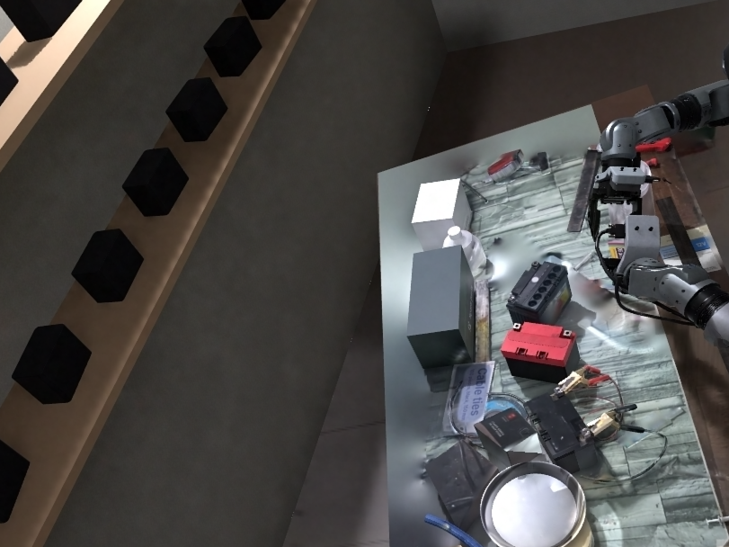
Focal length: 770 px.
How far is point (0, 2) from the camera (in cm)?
128.5
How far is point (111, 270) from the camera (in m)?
1.43
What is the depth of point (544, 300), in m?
1.39
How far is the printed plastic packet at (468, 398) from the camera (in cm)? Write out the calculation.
Real size ~ 8.0 cm
Edges: (447, 394), (487, 402)
Apparent size = sqrt((487 - 447)**2 + (402 - 394)**2) = 41 px
Distance = focal length * real size / apparent size = 770 * 8.0 / 41 = 150.2 cm
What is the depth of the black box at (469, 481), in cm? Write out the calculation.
Real size ~ 10.5 cm
Edges: (442, 501), (493, 464)
Apparent size = sqrt((493 - 442)**2 + (501 - 464)**2) = 63 px
Distance = focal length * real size / apparent size = 770 * 10.5 / 63 = 128.3 cm
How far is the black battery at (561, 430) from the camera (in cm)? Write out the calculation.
Real size ~ 13.8 cm
Edges: (542, 394), (582, 469)
Apparent size = sqrt((582 - 542)**2 + (469 - 394)**2) = 85 px
Distance = focal length * real size / apparent size = 770 * 13.8 / 85 = 125.0 cm
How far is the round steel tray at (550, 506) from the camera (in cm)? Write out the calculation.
Real size ~ 16.2 cm
Edges: (480, 509), (585, 509)
Apparent size = 585 - 480 = 105 px
Distance = focal length * real size / apparent size = 770 * 16.2 / 105 = 118.8 cm
